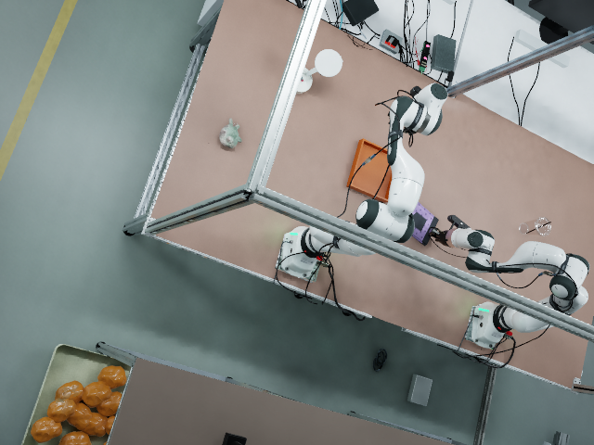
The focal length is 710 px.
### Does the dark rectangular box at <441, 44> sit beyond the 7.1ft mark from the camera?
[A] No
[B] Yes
B

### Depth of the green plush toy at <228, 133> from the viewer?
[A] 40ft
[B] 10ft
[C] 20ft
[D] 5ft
B

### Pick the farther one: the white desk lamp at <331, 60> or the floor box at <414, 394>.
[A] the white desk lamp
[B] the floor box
B

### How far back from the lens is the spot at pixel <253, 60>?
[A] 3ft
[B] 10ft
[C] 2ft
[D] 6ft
B

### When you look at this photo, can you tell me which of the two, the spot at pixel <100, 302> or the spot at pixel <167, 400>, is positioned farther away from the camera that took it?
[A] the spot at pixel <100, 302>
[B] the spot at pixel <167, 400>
A

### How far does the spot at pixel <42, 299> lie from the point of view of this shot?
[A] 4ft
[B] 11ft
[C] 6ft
B

